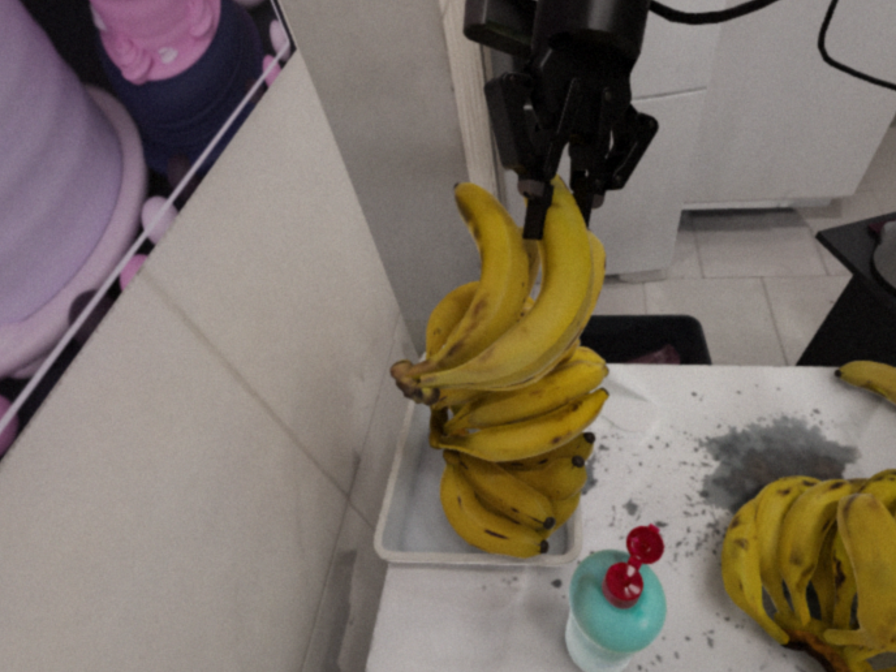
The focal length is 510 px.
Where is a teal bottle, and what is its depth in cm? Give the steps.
Pixel: (637, 627)
Edge pixels: (570, 610), (665, 617)
Apparent size = √((665 - 570)² + (617 - 610)²) = 95 px
Actual size ≈ 6.1 cm
Distance from the camera = focal length × actual size / apparent size = 510 × 6.1 / 95 = 32.7 cm
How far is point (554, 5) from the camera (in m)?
0.322
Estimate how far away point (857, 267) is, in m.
0.712
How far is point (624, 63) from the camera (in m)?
0.353
